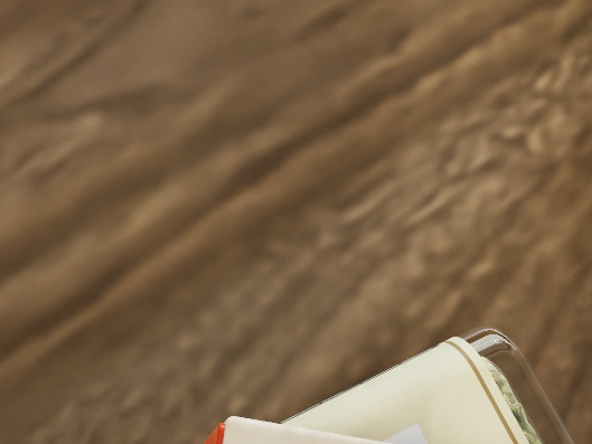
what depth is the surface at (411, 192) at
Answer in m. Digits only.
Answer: 0.209
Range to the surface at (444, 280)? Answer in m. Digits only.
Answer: 0.204
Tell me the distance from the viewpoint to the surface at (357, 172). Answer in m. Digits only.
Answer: 0.208
